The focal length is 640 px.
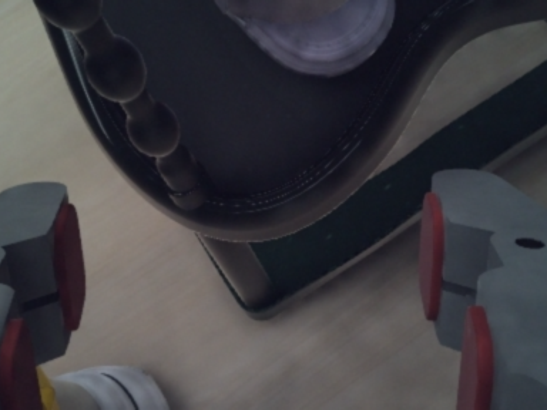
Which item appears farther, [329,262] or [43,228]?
[329,262]

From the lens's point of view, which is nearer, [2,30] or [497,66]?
[497,66]

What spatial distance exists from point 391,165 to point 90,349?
188 millimetres

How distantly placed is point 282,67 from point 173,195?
0.07m

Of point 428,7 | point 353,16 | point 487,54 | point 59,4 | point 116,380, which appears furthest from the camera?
point 487,54

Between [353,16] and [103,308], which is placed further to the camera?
[103,308]

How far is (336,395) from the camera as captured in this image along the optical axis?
29.5 centimetres

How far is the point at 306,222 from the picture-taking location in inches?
9.31

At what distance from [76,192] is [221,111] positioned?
7.03 inches

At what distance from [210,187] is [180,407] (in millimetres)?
132

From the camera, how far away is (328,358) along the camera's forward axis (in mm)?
304

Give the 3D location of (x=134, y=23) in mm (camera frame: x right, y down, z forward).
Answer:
(-55, -73, 252)

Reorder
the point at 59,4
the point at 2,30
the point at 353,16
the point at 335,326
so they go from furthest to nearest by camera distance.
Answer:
the point at 2,30, the point at 335,326, the point at 353,16, the point at 59,4

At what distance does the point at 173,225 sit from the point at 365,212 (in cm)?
10.9

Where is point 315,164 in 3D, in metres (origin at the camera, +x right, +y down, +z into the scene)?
(0.015, -0.015, 0.236)

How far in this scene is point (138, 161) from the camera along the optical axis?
235mm

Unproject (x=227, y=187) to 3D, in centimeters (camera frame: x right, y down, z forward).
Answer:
(-1.8, -0.7, 24.2)

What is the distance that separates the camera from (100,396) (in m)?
0.27

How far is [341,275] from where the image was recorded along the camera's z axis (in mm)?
323

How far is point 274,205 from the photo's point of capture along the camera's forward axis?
228 millimetres

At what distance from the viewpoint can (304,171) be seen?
0.777 ft

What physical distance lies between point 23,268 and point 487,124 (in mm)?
267

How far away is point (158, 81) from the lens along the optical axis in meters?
0.25
